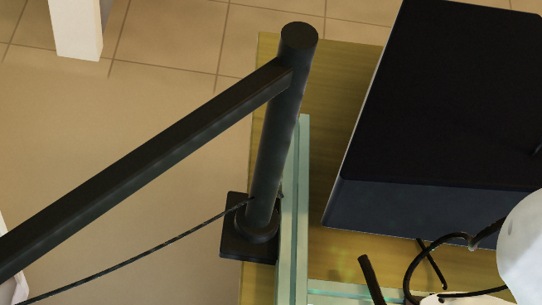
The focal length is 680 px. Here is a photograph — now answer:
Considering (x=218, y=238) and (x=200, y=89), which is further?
(x=200, y=89)

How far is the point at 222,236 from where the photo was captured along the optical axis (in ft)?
3.02

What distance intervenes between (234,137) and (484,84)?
3.781 ft

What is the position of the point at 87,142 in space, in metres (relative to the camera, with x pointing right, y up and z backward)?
(-0.529, 0.028, -1.941)

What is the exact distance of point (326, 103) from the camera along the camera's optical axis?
1.10 m

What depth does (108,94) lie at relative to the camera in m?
2.06

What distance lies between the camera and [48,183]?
184.5 cm

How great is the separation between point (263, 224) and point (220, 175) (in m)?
1.05

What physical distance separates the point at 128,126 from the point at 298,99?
1381 mm

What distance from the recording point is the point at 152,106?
2.05 m

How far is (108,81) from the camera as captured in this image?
82.01 inches

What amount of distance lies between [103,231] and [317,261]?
99.1 centimetres

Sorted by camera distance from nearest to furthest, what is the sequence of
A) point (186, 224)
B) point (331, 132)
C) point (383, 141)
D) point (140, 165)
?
point (140, 165)
point (383, 141)
point (331, 132)
point (186, 224)

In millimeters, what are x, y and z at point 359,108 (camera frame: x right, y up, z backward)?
(139, 70, -1104)

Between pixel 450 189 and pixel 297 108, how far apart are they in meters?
0.27

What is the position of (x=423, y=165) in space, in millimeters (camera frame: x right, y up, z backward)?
(189, -16, -867)

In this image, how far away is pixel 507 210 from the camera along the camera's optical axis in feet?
2.95

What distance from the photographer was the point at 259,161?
0.79 metres

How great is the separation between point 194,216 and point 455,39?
103.8 centimetres

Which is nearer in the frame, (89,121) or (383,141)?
(383,141)

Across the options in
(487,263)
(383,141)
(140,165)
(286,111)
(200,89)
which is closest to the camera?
(140,165)

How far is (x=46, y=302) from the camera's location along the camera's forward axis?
1649 millimetres

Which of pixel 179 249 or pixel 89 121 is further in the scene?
pixel 89 121
